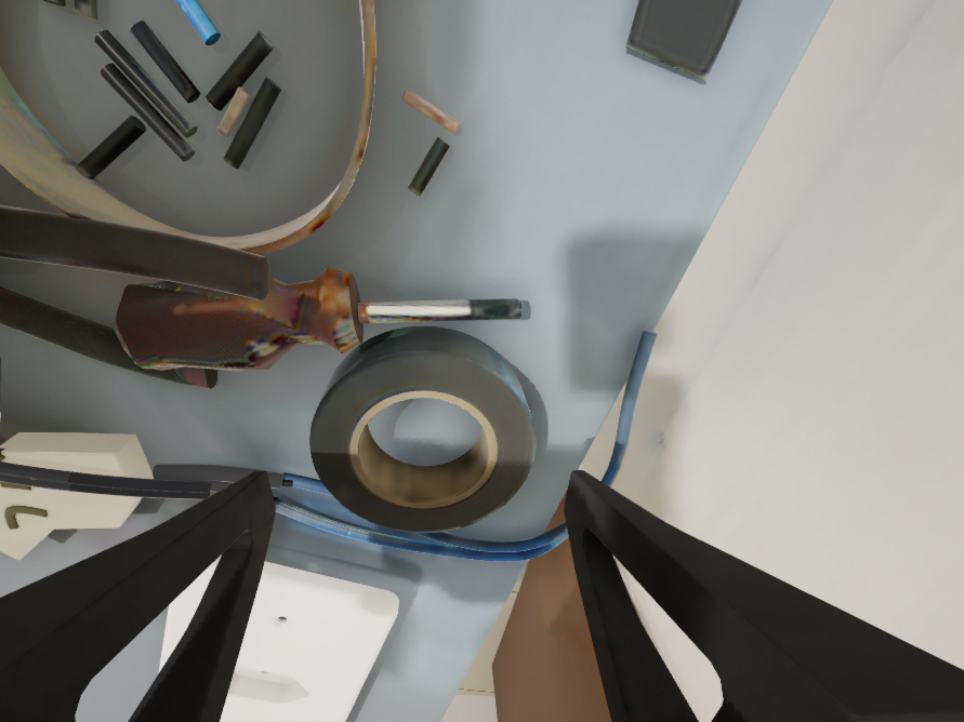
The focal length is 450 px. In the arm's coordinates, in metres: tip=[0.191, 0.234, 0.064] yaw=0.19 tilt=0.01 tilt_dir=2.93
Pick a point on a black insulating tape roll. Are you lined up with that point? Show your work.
Black insulating tape roll: at (375, 483)
Going straight down, the gripper lands at: (425, 420)
Gap right in the image ≈ -0.014 m
Gap up in the image ≈ -0.011 m
Image right, in the arm's axes = (cos(yaw), sin(yaw)) = (cos(0.19), sin(0.19)) = (0.982, 0.189)
Image up, in the arm's axes = (-sin(yaw), cos(yaw)) = (-0.189, 0.982)
Move = gap right * image right + gap up * image up = -0.014 * (0.982, 0.189) + (-0.011) * (-0.189, 0.982) = (-0.012, -0.013) m
Target = tip + move = (0.191, 0.234) + (-0.012, -0.013) = (0.179, 0.221) m
Length of the move = sqrt((-0.012)^2 + (-0.013)^2) = 0.018 m
Lined up (within 0.02 m)? 0.018 < 0.02, so yes
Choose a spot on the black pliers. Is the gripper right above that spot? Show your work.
Black pliers: at (44, 231)
Going straight down, the gripper lands at: (425, 420)
Gap right in the image ≈ -0.077 m
Gap up in the image ≈ 0.059 m
Image right, in the arm's axes = (cos(yaw), sin(yaw)) = (cos(0.19), sin(0.19)) = (0.982, 0.189)
Image up, in the arm's axes = (-sin(yaw), cos(yaw)) = (-0.189, 0.982)
Move = gap right * image right + gap up * image up = -0.077 * (0.982, 0.189) + 0.059 * (-0.189, 0.982) = (-0.087, 0.043) m
Target = tip + move = (0.191, 0.234) + (-0.087, 0.043) = (0.104, 0.277) m
Length of the move = sqrt((-0.087)^2 + 0.043^2) = 0.097 m
Lined up (within 0.02 m)? 0.097 >= 0.02, so no
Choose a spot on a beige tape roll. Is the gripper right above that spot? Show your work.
Beige tape roll: at (36, 162)
Going straight down, the gripper lands at: (425, 420)
Gap right in the image ≈ -0.080 m
Gap up in the image ≈ 0.071 m
Image right, in the arm's axes = (cos(yaw), sin(yaw)) = (cos(0.19), sin(0.19)) = (0.982, 0.189)
Image up, in the arm's axes = (-sin(yaw), cos(yaw)) = (-0.189, 0.982)
Move = gap right * image right + gap up * image up = -0.080 * (0.982, 0.189) + 0.071 * (-0.189, 0.982) = (-0.092, 0.055) m
Target = tip + move = (0.191, 0.234) + (-0.092, 0.055) = (0.099, 0.289) m
Length of the move = sqrt((-0.092)^2 + 0.055^2) = 0.107 m
Lined up (within 0.02 m)? 0.107 >= 0.02, so no
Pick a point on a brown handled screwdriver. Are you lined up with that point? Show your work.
Brown handled screwdriver: at (182, 332)
Going straight down, the gripper lands at: (425, 420)
Gap right in the image ≈ -0.054 m
Gap up in the image ≈ 0.039 m
Image right, in the arm's axes = (cos(yaw), sin(yaw)) = (cos(0.19), sin(0.19)) = (0.982, 0.189)
Image up, in the arm's axes = (-sin(yaw), cos(yaw)) = (-0.189, 0.982)
Move = gap right * image right + gap up * image up = -0.054 * (0.982, 0.189) + 0.039 * (-0.189, 0.982) = (-0.060, 0.028) m
Target = tip + move = (0.191, 0.234) + (-0.060, 0.028) = (0.131, 0.262) m
Length of the move = sqrt((-0.060)^2 + 0.028^2) = 0.066 m
Lined up (within 0.02 m)? 0.066 >= 0.02, so no
